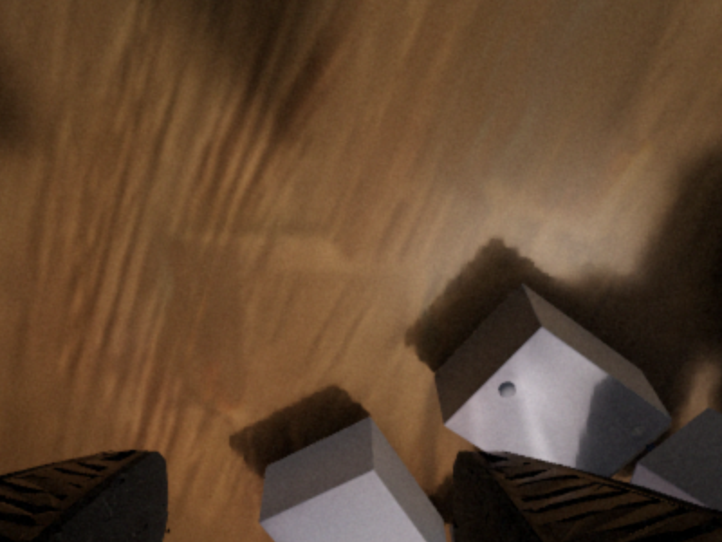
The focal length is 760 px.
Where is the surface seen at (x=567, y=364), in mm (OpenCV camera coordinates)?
(34, 15, 126)

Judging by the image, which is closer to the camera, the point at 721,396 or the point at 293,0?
the point at 293,0

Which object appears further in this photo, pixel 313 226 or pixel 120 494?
pixel 313 226

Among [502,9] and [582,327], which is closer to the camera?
[502,9]

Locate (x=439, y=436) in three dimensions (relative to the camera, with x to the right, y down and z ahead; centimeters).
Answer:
(1.6, 3.3, 15.2)

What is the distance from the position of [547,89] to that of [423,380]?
0.191ft

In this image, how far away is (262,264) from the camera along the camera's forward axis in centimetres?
13.5

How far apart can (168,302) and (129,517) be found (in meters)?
0.06

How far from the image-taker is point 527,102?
0.12 metres

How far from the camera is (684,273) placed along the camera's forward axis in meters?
0.14

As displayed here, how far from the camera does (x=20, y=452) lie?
152 mm

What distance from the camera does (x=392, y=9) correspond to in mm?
118

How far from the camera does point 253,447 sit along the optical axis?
0.15m

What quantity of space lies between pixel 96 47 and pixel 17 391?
69 mm

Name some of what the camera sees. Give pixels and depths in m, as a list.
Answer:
- white block [329, 533]: 0.141 m

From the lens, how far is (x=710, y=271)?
0.14 meters

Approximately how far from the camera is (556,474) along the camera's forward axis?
0.251 ft

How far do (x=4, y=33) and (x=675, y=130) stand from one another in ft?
0.35
